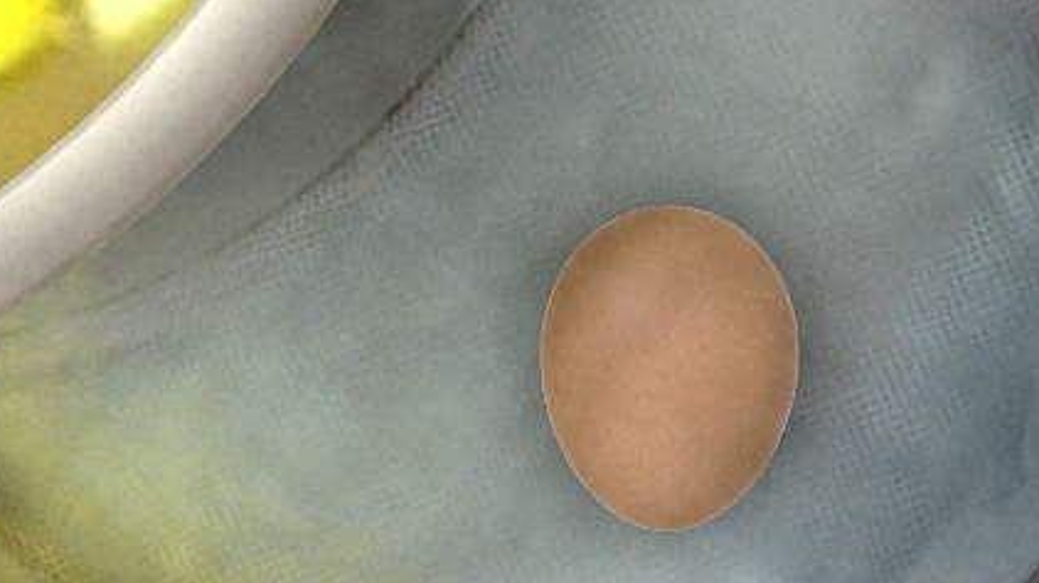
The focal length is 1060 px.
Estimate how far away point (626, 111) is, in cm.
19.1
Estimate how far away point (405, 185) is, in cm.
19.3
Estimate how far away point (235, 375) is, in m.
0.198
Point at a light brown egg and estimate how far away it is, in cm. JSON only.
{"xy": [678, 311], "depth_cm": 15.2}
